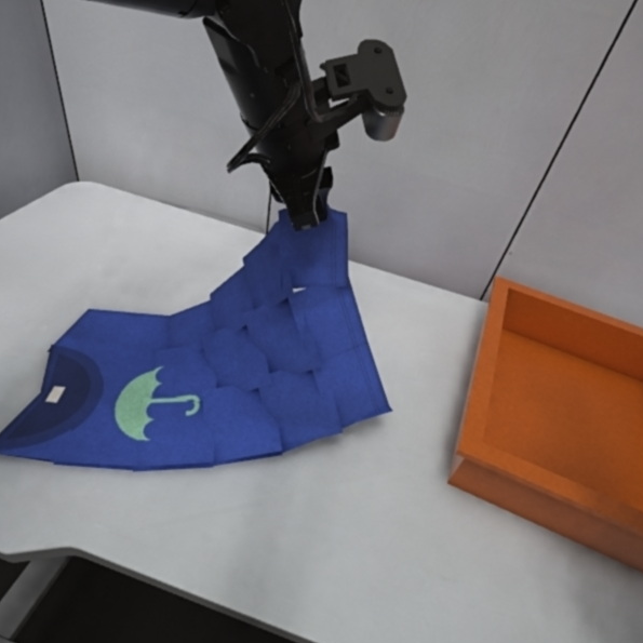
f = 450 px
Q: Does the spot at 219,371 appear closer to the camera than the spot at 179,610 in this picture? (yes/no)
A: yes
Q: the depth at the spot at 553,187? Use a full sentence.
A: The z-distance from the camera to the spot at 553,187 is 25.6 in.
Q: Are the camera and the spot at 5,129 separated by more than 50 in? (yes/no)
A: no
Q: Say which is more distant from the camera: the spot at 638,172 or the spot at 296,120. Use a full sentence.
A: Of the spot at 638,172 and the spot at 296,120, the camera is farther from the spot at 638,172.
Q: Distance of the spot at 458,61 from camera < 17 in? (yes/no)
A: no
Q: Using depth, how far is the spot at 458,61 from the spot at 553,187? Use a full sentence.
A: The real-world distance between the spot at 458,61 and the spot at 553,187 is approximately 8.6 in.
